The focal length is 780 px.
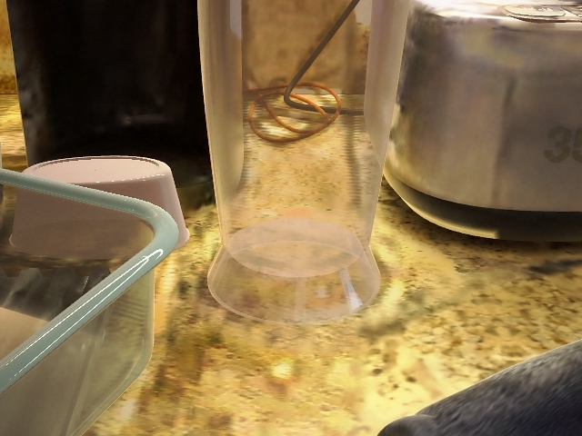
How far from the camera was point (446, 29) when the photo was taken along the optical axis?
40.1 cm

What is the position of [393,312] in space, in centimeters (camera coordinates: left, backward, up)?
(-5.0, -37.8, -4.6)

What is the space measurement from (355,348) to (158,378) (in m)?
0.088

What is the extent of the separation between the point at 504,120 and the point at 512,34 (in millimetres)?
43

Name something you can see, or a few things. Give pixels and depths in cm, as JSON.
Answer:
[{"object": "clear plastic cup", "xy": [278, 75], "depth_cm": 31.4}]

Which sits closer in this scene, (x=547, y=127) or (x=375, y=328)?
(x=375, y=328)

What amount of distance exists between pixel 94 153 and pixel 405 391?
284 millimetres

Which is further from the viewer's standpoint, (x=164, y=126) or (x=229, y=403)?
(x=164, y=126)

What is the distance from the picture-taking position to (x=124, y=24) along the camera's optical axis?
505mm

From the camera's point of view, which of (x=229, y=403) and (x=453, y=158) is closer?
(x=229, y=403)

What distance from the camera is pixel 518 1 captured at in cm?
42.6

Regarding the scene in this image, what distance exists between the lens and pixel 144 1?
0.499 metres

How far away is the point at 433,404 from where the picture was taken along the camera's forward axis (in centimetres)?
25.4

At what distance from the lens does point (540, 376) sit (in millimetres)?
258

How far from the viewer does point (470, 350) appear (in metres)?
0.349

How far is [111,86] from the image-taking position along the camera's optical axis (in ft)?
1.701

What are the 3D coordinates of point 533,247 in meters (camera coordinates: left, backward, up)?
(-0.138, -0.444, -0.017)

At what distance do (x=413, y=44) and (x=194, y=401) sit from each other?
0.229 metres
